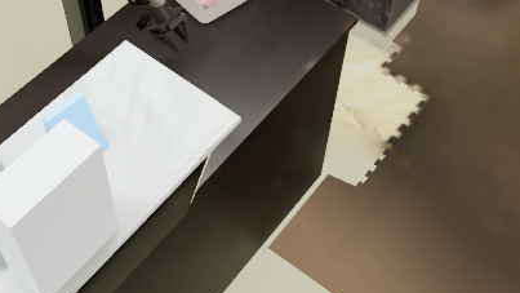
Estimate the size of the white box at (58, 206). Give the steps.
Actual size ≈ 24.3 cm
Edges: (2, 255), (105, 167)
Size in the image = √((105 - 2)² + (255 - 167)²) = 135 px
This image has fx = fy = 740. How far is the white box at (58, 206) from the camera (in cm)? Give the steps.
Distance = focal length · actual size / size in the image = 740 · 24.3 / 135 = 133.2 cm
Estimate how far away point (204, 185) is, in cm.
197.5
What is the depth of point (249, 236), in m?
2.60
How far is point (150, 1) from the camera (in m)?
1.95
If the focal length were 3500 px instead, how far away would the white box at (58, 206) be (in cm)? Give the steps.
Distance = focal length · actual size / size in the image = 3500 · 24.3 / 135 = 630.0 cm
